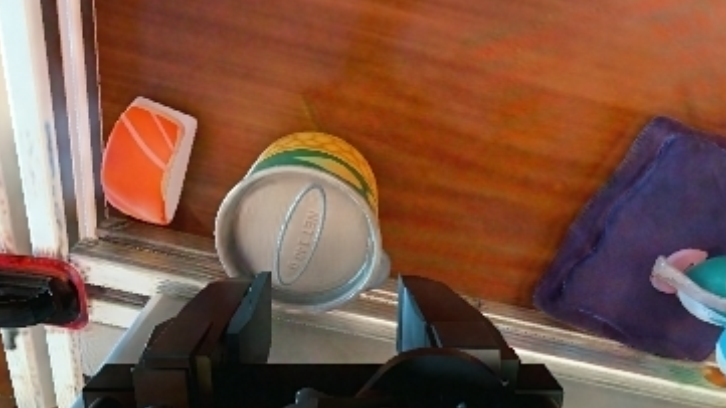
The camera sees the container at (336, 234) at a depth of 0.183 metres.
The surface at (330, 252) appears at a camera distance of 0.187 metres.
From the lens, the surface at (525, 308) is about 0.253 metres away.
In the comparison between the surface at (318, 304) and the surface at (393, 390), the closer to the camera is the surface at (393, 390).
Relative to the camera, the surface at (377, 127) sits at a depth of 0.211 metres.
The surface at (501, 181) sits 0.221 metres from the camera.
